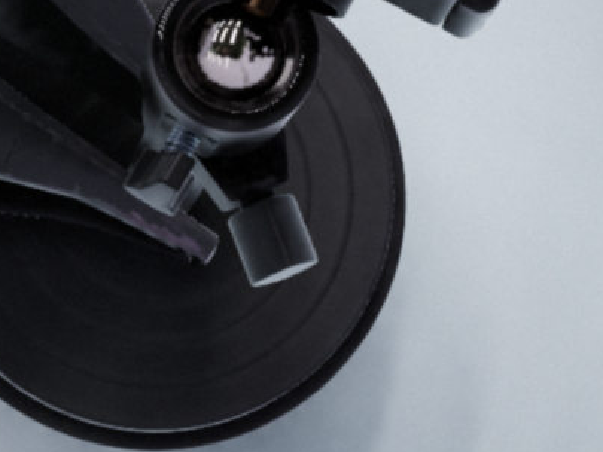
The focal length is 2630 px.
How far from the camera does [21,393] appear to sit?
1.897ft

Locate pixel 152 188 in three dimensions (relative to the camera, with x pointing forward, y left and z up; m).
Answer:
(0.423, 0.024, 0.006)

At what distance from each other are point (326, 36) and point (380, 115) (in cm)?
2.2

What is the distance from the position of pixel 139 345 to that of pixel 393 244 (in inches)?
2.48

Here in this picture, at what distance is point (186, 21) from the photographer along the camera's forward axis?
1.390 ft

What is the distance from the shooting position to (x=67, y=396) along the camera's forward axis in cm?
57.1

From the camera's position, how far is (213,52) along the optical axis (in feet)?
1.375

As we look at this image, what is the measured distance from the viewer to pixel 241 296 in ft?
1.892

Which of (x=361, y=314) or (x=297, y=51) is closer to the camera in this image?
(x=297, y=51)

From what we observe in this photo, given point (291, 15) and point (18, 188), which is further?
point (18, 188)

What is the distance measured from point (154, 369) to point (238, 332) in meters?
0.020

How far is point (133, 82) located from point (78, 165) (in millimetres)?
23

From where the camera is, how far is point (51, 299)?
0.572 metres

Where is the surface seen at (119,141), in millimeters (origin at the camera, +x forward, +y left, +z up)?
(575, 40, 18)

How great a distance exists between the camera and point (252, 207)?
44.4cm

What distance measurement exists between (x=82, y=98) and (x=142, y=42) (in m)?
0.059

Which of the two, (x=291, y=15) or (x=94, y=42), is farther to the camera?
(x=94, y=42)

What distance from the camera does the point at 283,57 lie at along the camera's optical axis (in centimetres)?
42.5

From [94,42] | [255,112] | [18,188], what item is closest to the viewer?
[255,112]

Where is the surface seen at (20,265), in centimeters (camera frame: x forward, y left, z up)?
(57.2, 6.1, -0.9)

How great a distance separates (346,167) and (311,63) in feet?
0.529

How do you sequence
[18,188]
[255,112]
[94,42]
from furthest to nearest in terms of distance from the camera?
[18,188] → [94,42] → [255,112]

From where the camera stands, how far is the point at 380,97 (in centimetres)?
59.5
